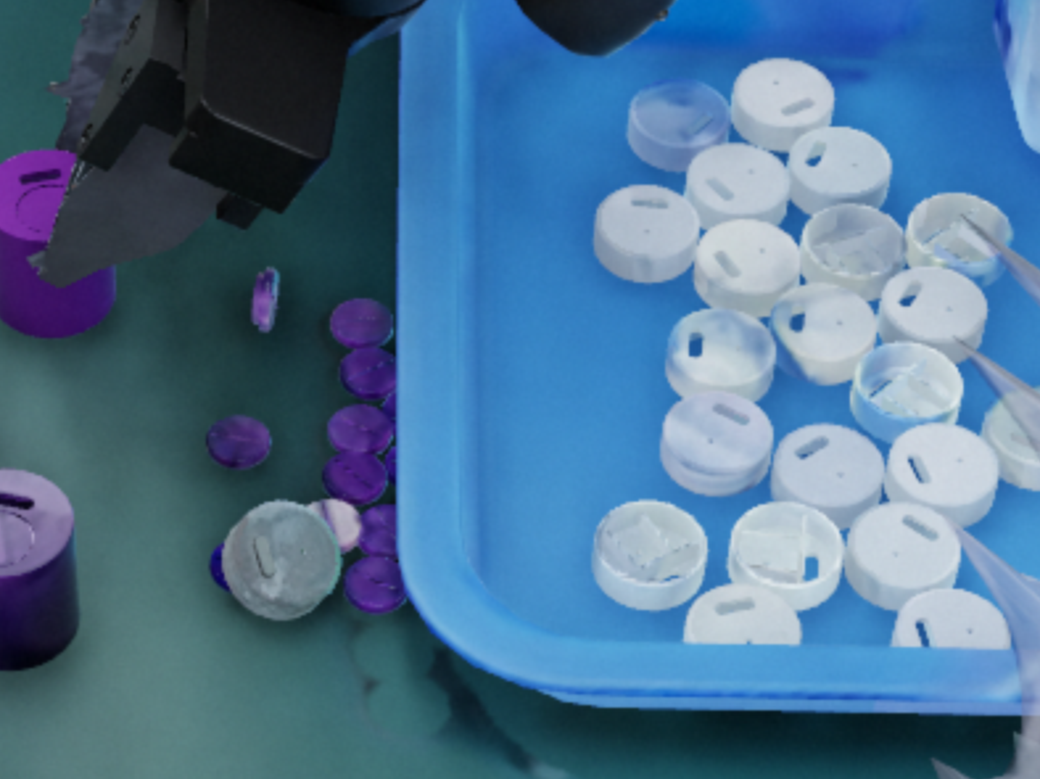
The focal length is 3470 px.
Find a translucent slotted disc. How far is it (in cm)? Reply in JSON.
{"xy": [663, 130], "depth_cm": 77.7}
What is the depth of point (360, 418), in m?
0.728
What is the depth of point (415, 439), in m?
0.692
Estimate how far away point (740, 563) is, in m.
0.697
